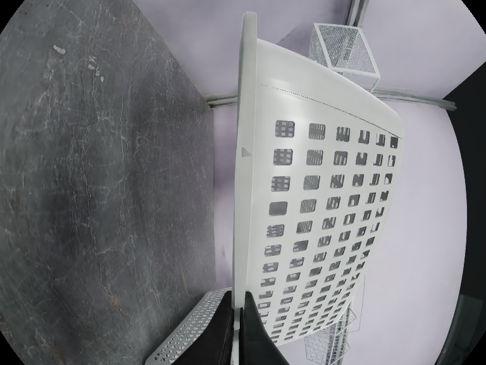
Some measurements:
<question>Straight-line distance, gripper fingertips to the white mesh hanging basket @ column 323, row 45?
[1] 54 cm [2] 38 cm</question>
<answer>[2]</answer>
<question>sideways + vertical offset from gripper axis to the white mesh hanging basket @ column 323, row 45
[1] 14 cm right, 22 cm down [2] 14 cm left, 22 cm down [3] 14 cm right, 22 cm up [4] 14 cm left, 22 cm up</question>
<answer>[3]</answer>
